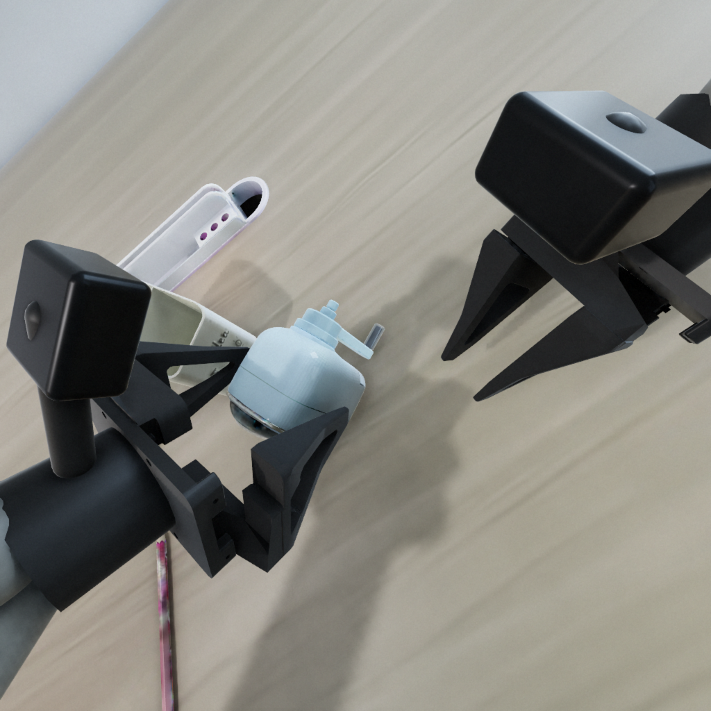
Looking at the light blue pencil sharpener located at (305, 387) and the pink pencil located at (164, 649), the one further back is the pink pencil.
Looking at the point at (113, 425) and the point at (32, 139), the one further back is the point at (32, 139).
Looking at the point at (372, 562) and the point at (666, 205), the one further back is the point at (372, 562).
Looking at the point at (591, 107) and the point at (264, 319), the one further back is the point at (264, 319).
